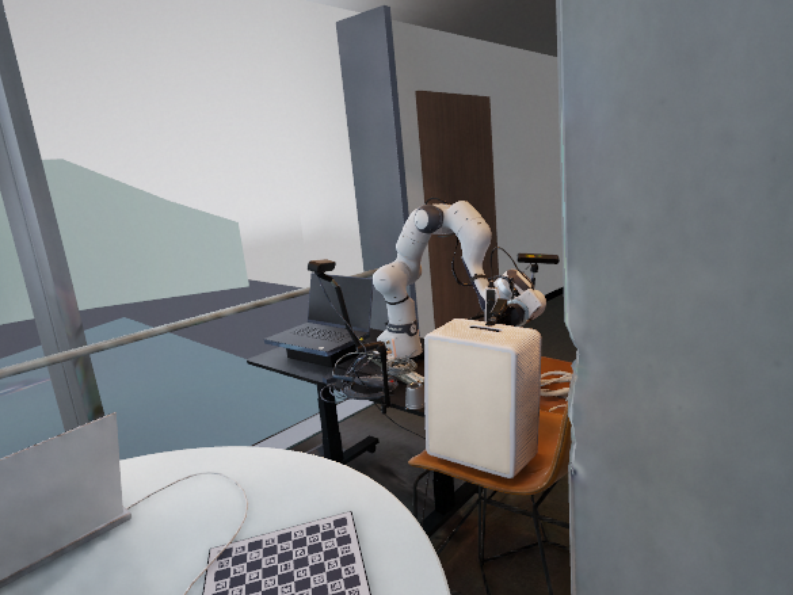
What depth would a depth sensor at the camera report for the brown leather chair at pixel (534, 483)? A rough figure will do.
around 134 cm
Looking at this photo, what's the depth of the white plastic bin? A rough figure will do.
around 137 cm
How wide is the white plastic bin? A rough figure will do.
around 32 cm
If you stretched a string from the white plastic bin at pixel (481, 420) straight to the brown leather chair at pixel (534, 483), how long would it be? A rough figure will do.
around 21 cm
